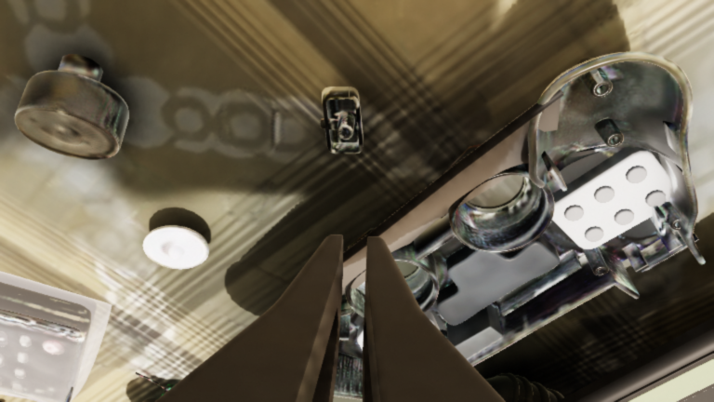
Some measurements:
**Question:** What's the camera depth reading for the grey rumble motor at (64, 108)?
**Answer:** 143mm

**Question:** how about the spot at pixel (123, 4), is it farther than 63mm from the camera
Return a boolean.
**Answer:** true

**Question:** Is the spot at pixel (522, 282) more in the foreground than the spot at pixel (528, 56)? Return a boolean.
**Answer:** false

**Question:** Estimate how far from the lens the spot at pixel (523, 100) is.
**Answer:** 162mm

**Question:** What's the camera depth reading for the spot at pixel (457, 140)?
**Answer:** 171mm

**Question:** how far away is the spot at pixel (286, 42) from the camera in this shot
**Answer:** 155mm

**Question:** I'm wondering how far the spot at pixel (123, 4) is from the grey rumble motor at (64, 108).
**Answer:** 32mm

